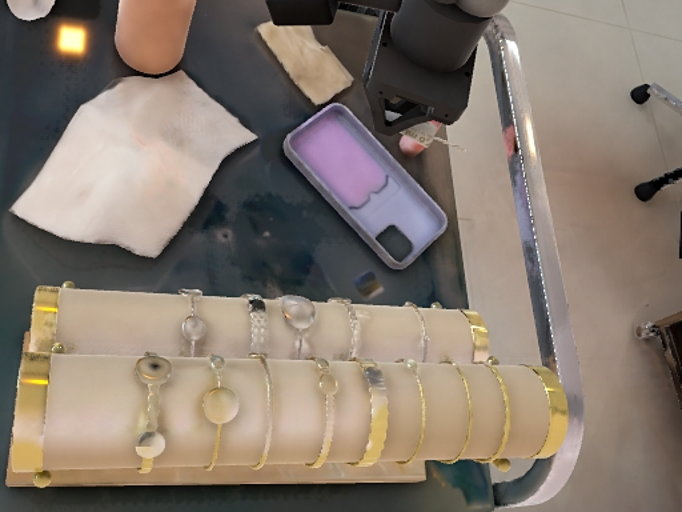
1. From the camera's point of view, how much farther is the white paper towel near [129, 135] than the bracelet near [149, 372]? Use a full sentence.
Relative to the bracelet near [149, 372], the white paper towel near [129, 135] is further back by 23.1 centimetres.
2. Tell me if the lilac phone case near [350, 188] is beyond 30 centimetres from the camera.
Yes
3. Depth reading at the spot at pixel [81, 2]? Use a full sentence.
The z-distance from the camera to the spot at pixel [81, 2] is 60.9 centimetres.
